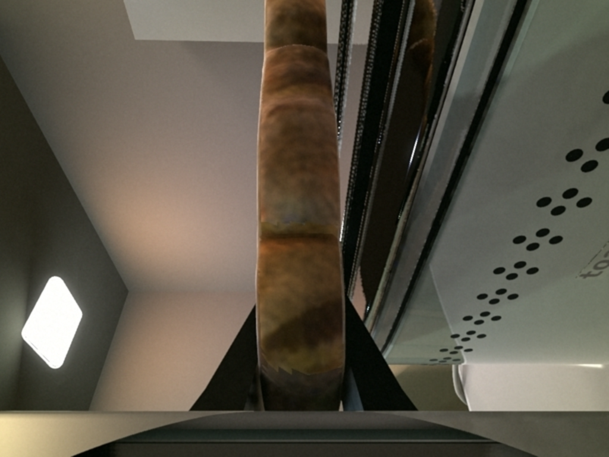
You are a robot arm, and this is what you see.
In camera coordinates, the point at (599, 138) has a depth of nine centimetres.
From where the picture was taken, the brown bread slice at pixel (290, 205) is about nine centimetres away.
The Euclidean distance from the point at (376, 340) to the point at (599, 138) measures eleven centimetres.
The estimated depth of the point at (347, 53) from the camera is nineteen centimetres.
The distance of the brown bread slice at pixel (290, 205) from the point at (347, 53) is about thirteen centimetres.
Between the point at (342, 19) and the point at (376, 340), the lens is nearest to the point at (376, 340).
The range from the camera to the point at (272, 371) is nine centimetres.
